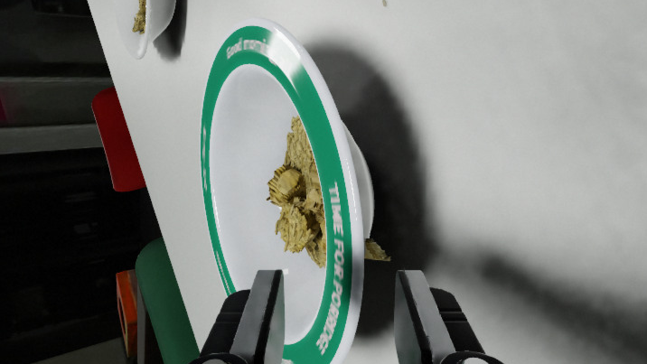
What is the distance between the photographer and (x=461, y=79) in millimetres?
144

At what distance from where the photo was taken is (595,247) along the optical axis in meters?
0.11

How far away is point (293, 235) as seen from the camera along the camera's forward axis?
0.20 meters

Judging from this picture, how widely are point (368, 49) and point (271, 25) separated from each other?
0.05m

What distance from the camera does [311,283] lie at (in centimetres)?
22.1

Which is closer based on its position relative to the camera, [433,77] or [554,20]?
[554,20]

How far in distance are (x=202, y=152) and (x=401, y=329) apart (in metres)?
0.19

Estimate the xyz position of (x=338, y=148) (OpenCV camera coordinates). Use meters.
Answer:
(0.005, -0.011, 0.130)

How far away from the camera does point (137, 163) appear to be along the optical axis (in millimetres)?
1013

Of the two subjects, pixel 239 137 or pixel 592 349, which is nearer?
pixel 592 349

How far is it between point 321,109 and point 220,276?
0.16 meters

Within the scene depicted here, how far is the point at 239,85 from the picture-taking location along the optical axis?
0.21 metres

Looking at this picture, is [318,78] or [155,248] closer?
[318,78]

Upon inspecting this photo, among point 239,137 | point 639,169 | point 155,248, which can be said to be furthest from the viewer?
point 155,248

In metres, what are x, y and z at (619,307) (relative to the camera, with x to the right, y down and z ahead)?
(0.080, 0.034, 0.110)

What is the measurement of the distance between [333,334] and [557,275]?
0.07 meters

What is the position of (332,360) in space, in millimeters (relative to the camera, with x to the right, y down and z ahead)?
(3, 65, 150)

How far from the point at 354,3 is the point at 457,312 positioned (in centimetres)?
14.6

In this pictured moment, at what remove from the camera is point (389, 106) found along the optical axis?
0.18 m

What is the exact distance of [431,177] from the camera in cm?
16.2

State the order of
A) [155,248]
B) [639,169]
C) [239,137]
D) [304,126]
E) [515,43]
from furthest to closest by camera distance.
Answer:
[155,248]
[239,137]
[304,126]
[515,43]
[639,169]

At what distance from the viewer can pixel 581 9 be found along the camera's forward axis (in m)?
0.11

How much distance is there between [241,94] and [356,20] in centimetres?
7.0
